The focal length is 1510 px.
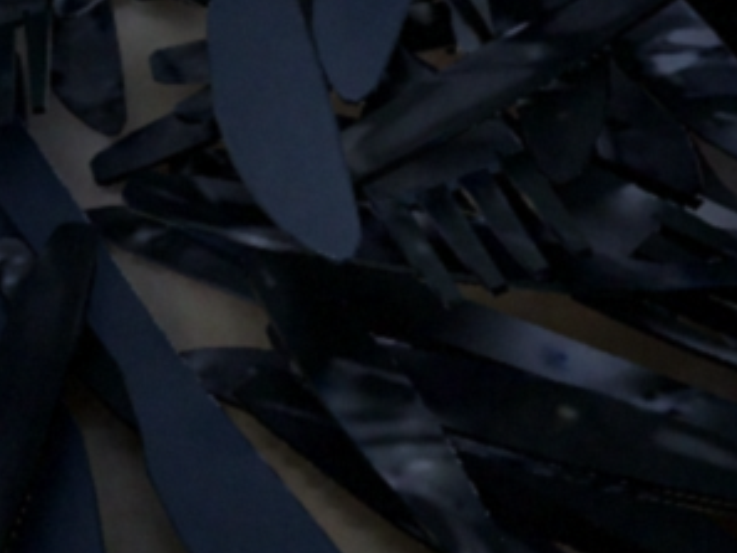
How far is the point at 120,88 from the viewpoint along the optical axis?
31.6 cm

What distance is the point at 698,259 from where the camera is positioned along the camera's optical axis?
0.240m

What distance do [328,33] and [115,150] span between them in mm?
64

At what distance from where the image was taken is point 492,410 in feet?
0.772

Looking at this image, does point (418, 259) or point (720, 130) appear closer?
point (418, 259)

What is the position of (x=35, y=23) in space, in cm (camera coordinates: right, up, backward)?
(-6.4, 4.9, -29.4)

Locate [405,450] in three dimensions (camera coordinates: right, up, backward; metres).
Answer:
(0.006, -0.026, -0.229)

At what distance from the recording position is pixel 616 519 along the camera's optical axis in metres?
0.237

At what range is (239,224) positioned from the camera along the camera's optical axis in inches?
9.28

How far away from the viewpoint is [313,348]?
24.8 centimetres

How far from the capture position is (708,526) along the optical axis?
9.25 inches

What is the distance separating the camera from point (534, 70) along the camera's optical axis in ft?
0.789

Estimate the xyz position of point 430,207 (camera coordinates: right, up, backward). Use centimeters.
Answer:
(1.0, 1.1, -23.3)

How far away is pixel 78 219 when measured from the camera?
0.918 feet

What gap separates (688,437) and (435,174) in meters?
0.056

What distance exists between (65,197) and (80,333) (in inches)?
1.51

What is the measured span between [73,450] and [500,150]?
0.281ft

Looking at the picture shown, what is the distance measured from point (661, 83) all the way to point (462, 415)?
0.070 m

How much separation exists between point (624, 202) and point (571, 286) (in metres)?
0.025
